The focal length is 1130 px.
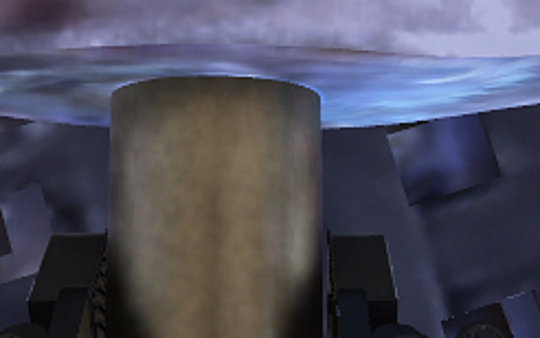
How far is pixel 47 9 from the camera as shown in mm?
146

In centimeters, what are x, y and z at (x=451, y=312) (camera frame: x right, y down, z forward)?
(3.5, 2.8, 21.9)

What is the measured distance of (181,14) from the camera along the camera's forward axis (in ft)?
0.47

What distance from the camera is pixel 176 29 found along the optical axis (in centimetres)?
14.3

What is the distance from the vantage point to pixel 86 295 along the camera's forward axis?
0.15 metres

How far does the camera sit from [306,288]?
0.16 m

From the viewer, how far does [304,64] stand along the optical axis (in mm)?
149

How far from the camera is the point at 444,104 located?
0.18 meters

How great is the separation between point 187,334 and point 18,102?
4.9cm

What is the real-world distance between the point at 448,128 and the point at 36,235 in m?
0.09

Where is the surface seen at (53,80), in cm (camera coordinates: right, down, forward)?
(-3.0, -1.2, 15.8)

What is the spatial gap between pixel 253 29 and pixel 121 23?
1.7 cm

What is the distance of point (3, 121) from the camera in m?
0.23

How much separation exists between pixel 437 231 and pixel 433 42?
0.08m

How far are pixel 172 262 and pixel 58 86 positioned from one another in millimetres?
31

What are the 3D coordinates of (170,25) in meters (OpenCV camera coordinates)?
(-0.013, -0.018, 0.142)

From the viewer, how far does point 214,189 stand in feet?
0.50
